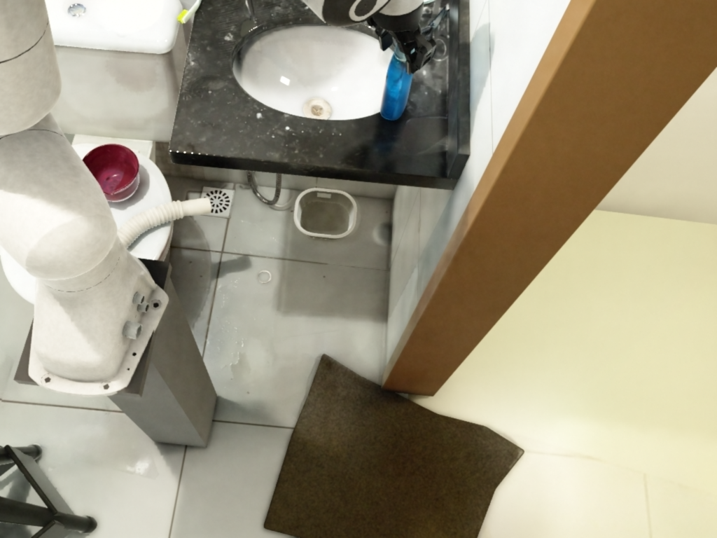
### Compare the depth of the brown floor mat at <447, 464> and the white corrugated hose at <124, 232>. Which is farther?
brown floor mat

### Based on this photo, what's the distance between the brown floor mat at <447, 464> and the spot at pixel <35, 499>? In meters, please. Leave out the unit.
1.05

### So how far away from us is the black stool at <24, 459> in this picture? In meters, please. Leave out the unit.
1.55

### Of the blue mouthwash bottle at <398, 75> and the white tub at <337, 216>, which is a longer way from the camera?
white tub

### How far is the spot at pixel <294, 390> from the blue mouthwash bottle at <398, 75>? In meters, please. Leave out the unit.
1.02

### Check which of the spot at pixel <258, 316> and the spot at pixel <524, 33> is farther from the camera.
spot at pixel <258, 316>

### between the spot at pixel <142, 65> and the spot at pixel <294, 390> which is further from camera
spot at pixel <294, 390>

